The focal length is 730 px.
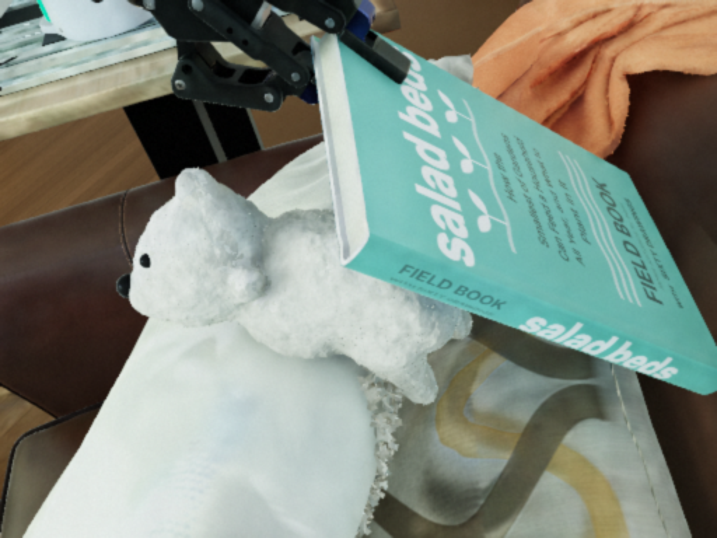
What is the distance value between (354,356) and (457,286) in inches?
3.52

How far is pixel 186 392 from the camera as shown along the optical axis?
0.382 meters

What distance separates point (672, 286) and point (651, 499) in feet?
0.386

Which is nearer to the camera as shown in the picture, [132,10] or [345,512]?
[345,512]

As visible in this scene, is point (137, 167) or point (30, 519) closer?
point (30, 519)

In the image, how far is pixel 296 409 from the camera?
35.6 cm

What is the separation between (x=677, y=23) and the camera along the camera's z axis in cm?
53.6

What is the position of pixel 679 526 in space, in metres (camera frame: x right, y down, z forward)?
(0.173, 0.139, 0.395)

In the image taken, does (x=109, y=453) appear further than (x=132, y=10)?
No

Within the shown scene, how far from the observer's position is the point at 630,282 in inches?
15.14

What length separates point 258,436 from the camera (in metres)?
0.349

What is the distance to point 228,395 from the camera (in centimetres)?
36.8

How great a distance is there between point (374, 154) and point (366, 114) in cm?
2.7

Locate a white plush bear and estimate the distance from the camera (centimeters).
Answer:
[251,264], 36.5 centimeters

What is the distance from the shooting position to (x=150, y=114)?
98.5 cm

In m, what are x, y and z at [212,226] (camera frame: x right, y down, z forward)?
(-0.071, -0.021, 0.356)

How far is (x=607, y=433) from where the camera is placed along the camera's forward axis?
411mm

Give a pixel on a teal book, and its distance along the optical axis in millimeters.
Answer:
(465, 178), 344 millimeters

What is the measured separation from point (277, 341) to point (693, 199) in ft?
0.947
